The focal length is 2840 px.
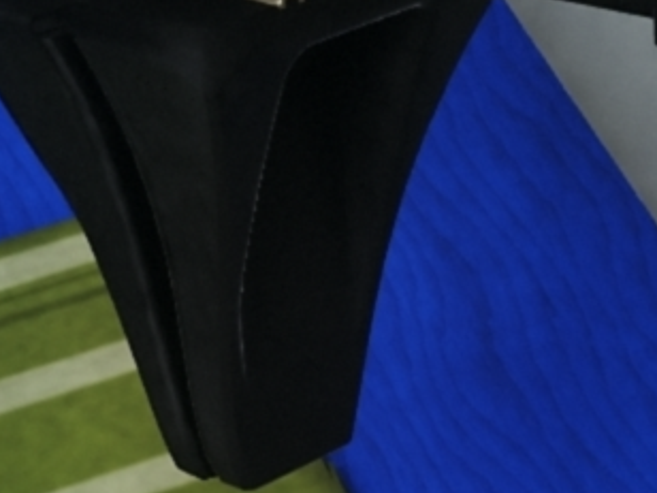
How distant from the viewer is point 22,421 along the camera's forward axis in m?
0.482

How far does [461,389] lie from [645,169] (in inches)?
6.08

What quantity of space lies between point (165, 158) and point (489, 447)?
154 millimetres

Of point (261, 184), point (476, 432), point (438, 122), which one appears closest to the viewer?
point (261, 184)

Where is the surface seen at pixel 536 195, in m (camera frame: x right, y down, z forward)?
(0.038, -0.009, 0.524)

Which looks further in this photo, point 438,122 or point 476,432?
point 438,122

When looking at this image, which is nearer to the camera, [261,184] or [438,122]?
[261,184]

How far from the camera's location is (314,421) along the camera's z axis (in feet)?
1.240

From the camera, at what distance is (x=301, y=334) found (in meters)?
0.371

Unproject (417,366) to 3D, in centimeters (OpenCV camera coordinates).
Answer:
(1.5, 2.1, 49.7)

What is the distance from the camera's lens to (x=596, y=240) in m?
0.517

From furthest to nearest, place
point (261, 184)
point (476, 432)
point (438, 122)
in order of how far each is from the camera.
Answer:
point (438, 122)
point (476, 432)
point (261, 184)

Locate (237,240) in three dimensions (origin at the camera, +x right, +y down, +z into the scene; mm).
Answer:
(-11, -1, 349)

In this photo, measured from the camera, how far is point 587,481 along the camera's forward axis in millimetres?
481

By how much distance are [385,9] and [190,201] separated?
33mm

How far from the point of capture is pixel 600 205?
0.522 meters

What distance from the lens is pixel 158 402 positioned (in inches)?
14.70

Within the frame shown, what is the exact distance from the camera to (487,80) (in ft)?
1.780

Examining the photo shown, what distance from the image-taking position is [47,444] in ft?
1.570

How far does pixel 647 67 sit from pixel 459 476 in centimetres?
19.8

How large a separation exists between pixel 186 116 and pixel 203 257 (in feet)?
0.078

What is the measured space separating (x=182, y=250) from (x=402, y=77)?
0.035 m
